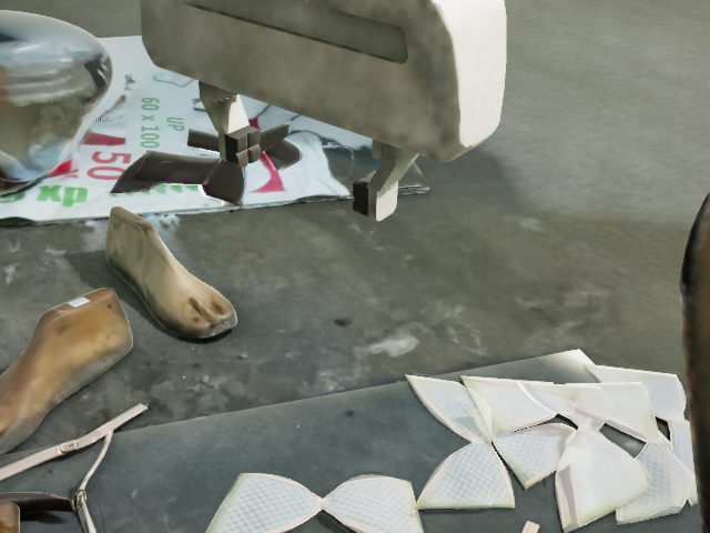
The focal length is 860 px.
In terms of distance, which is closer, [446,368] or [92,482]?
[92,482]

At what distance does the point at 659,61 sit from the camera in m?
2.00

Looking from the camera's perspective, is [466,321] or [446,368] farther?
[466,321]

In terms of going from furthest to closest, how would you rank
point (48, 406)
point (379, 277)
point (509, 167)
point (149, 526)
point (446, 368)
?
point (509, 167) → point (379, 277) → point (446, 368) → point (48, 406) → point (149, 526)

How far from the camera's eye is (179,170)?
55.92 inches

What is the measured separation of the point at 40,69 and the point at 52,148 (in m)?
0.13

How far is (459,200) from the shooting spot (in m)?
1.40

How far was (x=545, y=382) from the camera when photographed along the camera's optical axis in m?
1.02

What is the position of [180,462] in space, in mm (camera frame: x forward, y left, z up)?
(897, 181, -203)

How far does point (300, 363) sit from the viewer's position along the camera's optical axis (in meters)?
1.05

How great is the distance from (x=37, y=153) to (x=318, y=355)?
23.29 inches

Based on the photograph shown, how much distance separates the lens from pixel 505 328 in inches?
43.94

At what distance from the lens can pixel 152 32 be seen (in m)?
0.45

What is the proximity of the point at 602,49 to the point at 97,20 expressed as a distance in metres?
1.23

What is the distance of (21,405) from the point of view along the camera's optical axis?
0.92 meters

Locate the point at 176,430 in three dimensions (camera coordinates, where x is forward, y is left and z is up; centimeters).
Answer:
(93.6, 19.3, -17.7)

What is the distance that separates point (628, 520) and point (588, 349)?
27.8 centimetres
